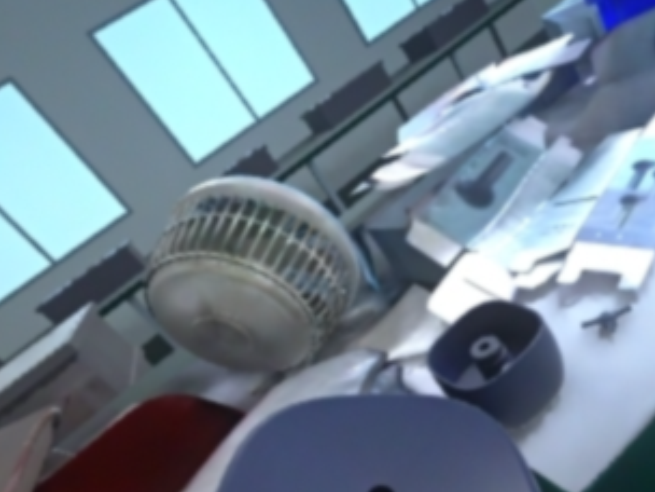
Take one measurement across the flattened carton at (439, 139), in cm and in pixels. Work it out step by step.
Real size ≈ 33.1 cm
Endpoints: (349, 194), (555, 70)
Size in pixels = √((555 − 349)² + (194 − 70)²) = 240 px
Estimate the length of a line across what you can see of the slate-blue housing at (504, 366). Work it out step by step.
Real size ≈ 9.6 cm
Endpoints: (458, 319), (544, 406)
Size in pixels = √((544 − 458)² + (406 − 319)²) = 122 px
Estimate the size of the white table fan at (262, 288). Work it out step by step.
Real size ≈ 23.1 cm
Endpoints: (177, 203), (321, 347)
Size in pixels = √((321 − 177)² + (347 − 203)²) = 204 px
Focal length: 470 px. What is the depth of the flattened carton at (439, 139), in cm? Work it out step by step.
Depth = focal length × real size / size in pixels = 470 × 33.1 / 240 = 64.8 cm
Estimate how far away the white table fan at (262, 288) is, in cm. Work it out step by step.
Depth = focal length × real size / size in pixels = 470 × 23.1 / 204 = 53.2 cm
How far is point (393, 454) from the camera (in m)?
0.12
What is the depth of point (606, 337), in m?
0.36
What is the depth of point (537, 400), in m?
0.33
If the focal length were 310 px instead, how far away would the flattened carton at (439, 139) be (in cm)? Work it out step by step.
Depth = focal length × real size / size in pixels = 310 × 33.1 / 240 = 42.8 cm
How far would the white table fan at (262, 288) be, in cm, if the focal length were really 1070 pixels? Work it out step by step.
Depth = focal length × real size / size in pixels = 1070 × 23.1 / 204 = 121.2 cm
